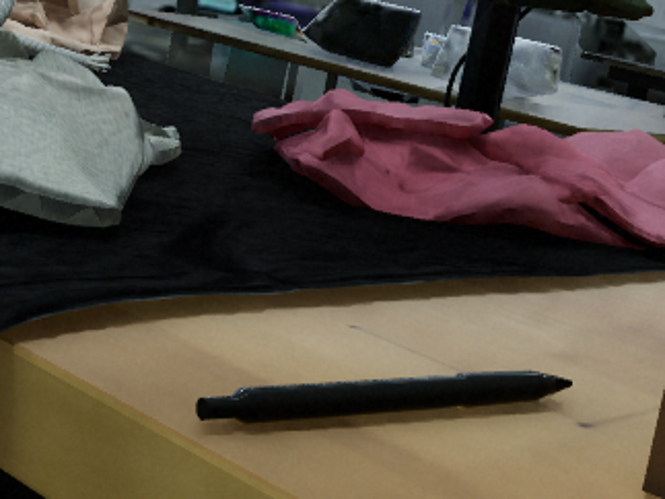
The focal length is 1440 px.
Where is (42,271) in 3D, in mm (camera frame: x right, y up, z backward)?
(-99, -7, -495)

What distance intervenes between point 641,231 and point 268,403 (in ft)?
1.297

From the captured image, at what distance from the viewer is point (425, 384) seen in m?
0.420

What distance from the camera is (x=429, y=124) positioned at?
772mm

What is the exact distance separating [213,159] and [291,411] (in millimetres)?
429

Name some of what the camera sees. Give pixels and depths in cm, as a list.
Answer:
- pen [493,386]: 43.5 cm
- pink cloth [542,170]: 76.5 cm

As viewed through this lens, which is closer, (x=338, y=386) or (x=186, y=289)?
(x=338, y=386)

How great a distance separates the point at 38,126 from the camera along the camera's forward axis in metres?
0.582

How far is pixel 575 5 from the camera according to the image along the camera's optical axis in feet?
2.232

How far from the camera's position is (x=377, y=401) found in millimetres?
408

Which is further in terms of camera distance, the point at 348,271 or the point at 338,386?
the point at 348,271

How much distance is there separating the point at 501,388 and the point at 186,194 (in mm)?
293

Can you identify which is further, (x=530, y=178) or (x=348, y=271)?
(x=530, y=178)

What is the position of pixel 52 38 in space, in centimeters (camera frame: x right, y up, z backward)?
(-22.4, 16.9, -116.0)

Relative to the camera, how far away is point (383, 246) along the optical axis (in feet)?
2.140

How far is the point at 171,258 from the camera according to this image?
0.533 meters

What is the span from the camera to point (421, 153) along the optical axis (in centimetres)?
76.8

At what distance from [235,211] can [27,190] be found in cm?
13.6
